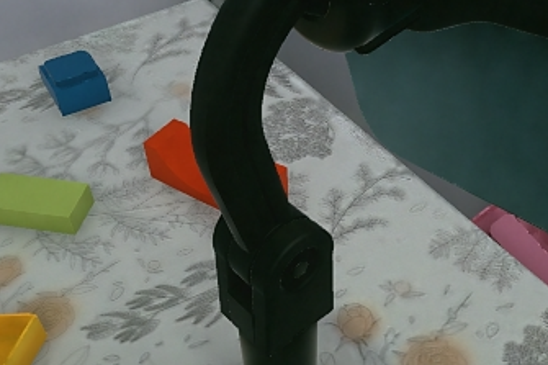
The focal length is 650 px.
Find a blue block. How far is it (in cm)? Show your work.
Pixel: (85, 79)
Edge pixels: (47, 91), (102, 72)
Span in pixels = √((102 - 47)² + (91 - 72)²) = 58 px
True span ≈ 3.5 cm
Depth = focal length · true span / span in pixels = 650 · 3.5 / 58 = 39.2 cm
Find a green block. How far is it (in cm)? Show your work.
Pixel: (66, 200)
Edge pixels: (32, 229), (39, 176)
Span in pixels = √((39 - 32)² + (229 - 176)²) = 53 px
True span ≈ 2.8 cm
Depth = focal length · true span / span in pixels = 650 · 2.8 / 53 = 34.3 cm
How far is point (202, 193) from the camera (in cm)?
33.8
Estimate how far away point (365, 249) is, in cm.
31.9
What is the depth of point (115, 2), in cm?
47.6
